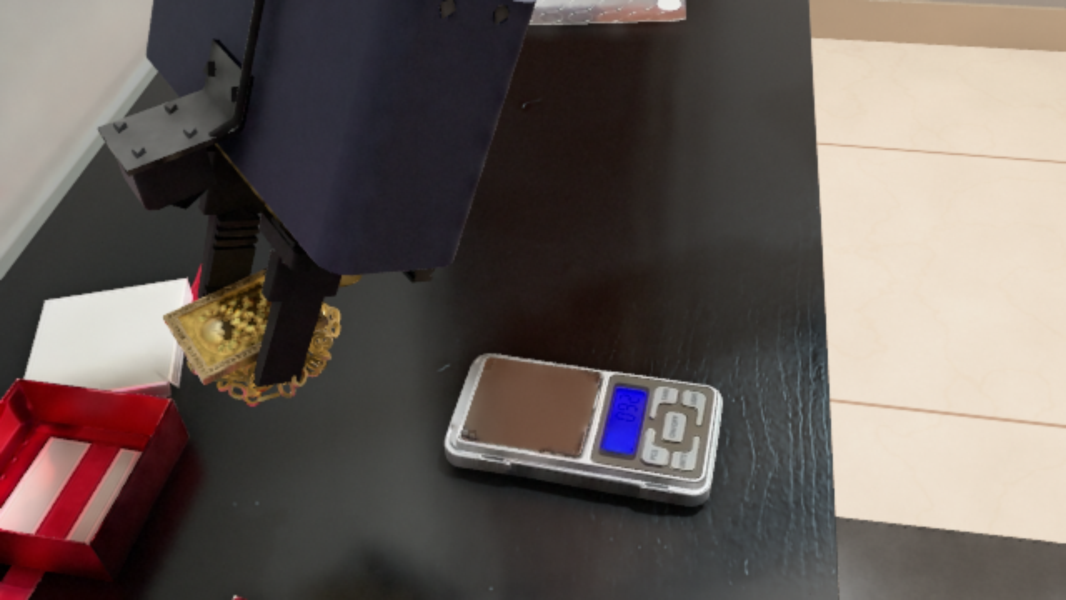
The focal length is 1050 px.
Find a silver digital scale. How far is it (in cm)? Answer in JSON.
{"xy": [545, 439], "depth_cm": 45.7}
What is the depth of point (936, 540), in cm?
91.3
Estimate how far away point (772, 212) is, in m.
0.59
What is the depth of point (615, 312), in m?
0.54
